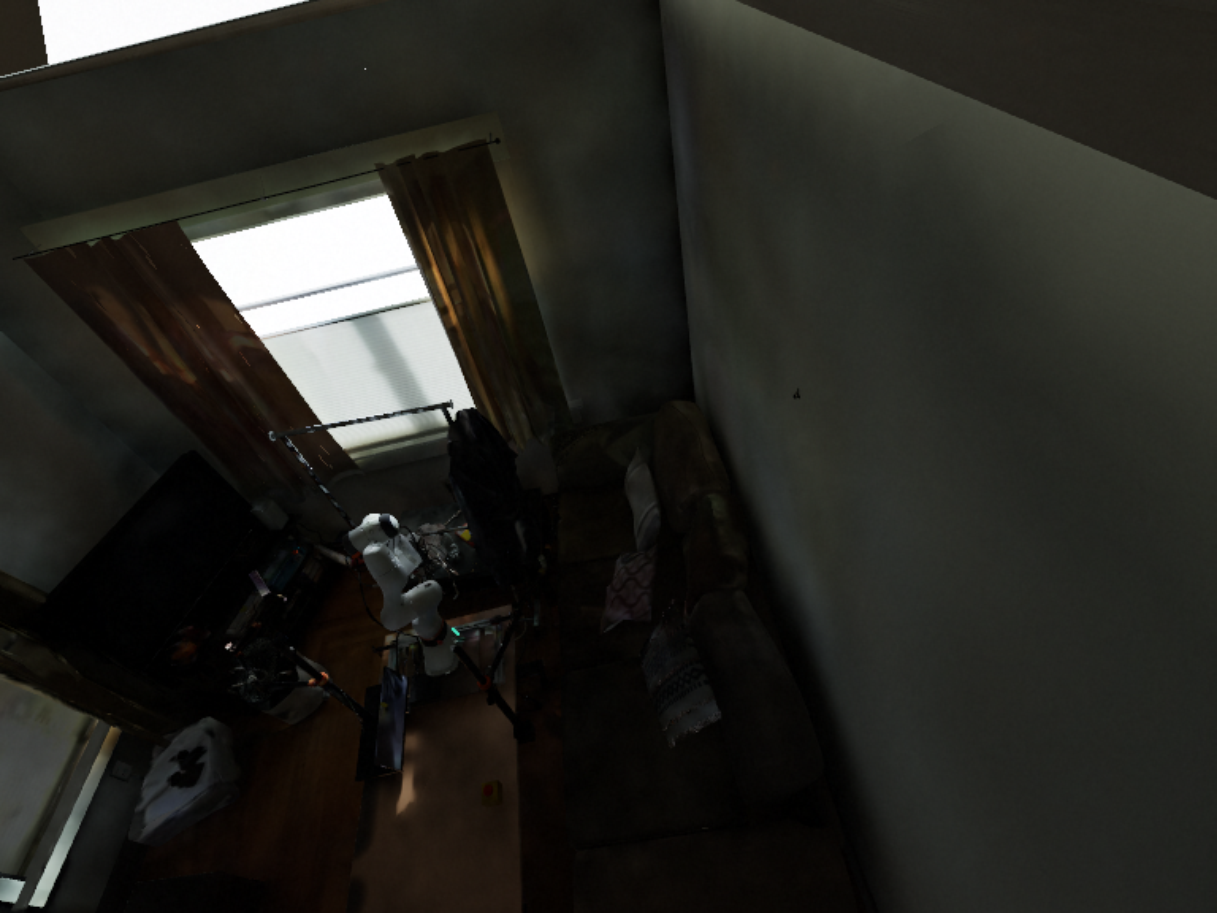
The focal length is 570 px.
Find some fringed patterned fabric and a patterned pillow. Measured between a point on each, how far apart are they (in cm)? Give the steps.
Fringed patterned fabric: at (664, 649), depth ~ 237.3 cm
Patterned pillow: at (631, 590), depth ~ 267.6 cm
Gap across the image ~ 21.4 cm
Depth gap = 267.6 - 237.3 = 30.3 cm
Straight-line distance = sqrt(gap across the image**2 + depth gap**2) = sqrt(21.4**2 + 30.3**2) = 37.1 cm
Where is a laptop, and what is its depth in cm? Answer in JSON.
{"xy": [385, 742], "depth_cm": 217.4}
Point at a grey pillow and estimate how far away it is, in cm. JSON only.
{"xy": [634, 479], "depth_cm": 322.2}
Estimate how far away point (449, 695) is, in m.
2.381
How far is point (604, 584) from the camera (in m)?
3.000
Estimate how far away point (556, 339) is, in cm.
323.3
